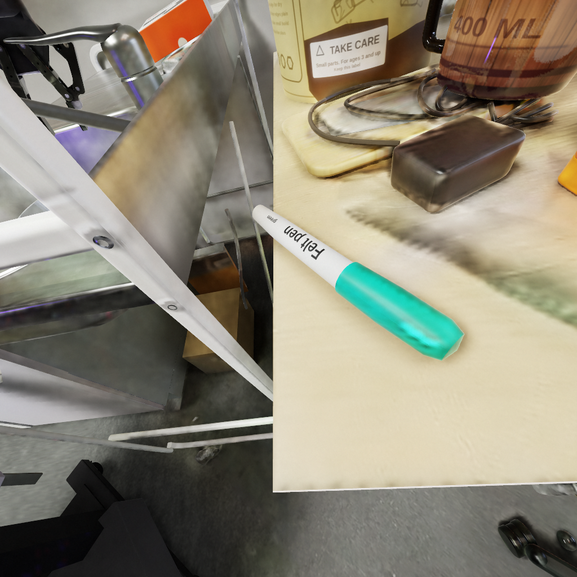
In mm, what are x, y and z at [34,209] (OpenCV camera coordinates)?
(-509, -159, 494)

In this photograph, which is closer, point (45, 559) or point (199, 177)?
point (199, 177)

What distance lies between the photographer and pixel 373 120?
0.676 ft

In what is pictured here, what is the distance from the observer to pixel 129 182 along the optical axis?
0.150 meters

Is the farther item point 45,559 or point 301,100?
point 45,559

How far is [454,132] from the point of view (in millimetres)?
141

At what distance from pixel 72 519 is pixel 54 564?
7.8cm

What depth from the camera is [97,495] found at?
2.701ft

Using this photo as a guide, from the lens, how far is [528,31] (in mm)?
144

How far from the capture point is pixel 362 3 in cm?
20.9

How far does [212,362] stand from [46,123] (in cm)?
83.1

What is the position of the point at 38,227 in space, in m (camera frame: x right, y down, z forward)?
(-0.117, -0.029, 0.115)

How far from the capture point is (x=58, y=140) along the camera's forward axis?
497 mm

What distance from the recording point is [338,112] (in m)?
0.229

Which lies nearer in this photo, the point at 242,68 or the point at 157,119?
the point at 157,119

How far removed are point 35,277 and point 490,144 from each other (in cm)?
32.6

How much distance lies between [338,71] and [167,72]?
0.581 m
